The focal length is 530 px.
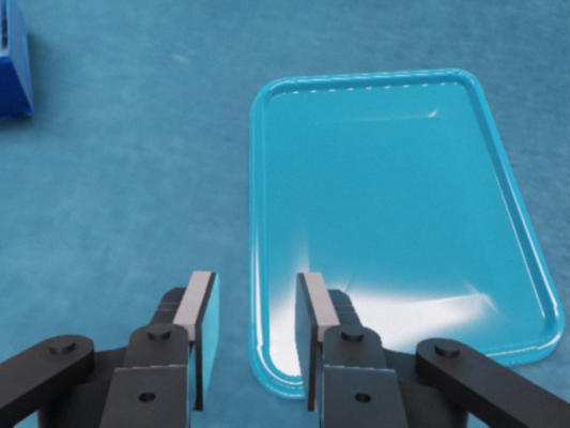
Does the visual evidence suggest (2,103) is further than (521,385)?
Yes

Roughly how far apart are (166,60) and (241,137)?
0.057m

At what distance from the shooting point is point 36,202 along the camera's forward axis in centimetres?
21.7

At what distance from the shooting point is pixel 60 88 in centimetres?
24.4

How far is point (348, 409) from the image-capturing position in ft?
0.260

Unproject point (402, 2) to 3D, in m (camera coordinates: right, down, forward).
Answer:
(0.062, -0.112, 0.284)

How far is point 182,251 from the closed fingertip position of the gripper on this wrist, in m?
0.070

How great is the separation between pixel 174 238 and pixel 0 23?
4.31 inches

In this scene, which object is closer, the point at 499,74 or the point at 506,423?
the point at 506,423

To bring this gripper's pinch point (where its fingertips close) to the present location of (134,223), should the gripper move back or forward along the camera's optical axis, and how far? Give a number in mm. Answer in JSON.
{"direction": "forward", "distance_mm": 65}

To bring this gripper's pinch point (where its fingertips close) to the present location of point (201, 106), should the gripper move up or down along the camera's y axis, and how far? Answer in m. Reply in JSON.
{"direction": "up", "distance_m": 0.078}

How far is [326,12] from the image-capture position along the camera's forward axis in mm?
277

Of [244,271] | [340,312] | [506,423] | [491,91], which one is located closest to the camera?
[506,423]

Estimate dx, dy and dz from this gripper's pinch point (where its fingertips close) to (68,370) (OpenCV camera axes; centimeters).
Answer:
(-3.2, 0.1, -5.3)

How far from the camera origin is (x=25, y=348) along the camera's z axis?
0.191m

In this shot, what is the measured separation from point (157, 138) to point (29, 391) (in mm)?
159

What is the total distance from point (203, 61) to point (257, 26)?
0.116 ft

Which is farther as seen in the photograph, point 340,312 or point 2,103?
point 2,103

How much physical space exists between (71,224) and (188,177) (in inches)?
2.02

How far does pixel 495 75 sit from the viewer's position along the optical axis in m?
0.265

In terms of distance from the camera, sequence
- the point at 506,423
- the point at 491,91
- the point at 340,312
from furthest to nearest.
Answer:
the point at 491,91, the point at 340,312, the point at 506,423

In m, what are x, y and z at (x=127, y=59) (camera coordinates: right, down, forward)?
(-0.076, -0.074, 0.254)

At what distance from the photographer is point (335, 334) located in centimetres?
11.3

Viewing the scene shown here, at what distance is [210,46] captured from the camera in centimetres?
26.1

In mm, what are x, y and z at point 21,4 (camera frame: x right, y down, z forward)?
(-133, -105, 266)

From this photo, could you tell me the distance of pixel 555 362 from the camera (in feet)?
0.662
